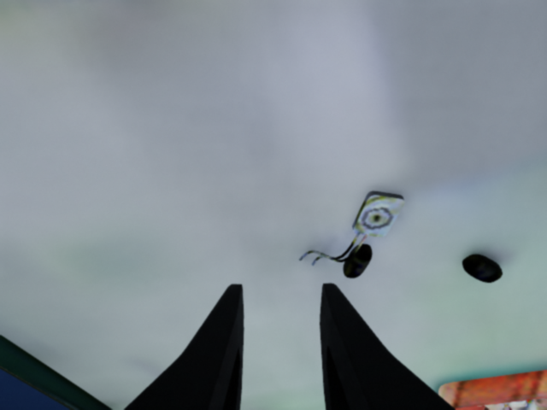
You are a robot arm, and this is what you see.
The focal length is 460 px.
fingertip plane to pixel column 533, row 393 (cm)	9
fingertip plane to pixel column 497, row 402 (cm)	8
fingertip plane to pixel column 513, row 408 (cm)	10
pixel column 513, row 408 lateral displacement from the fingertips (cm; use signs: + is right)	16
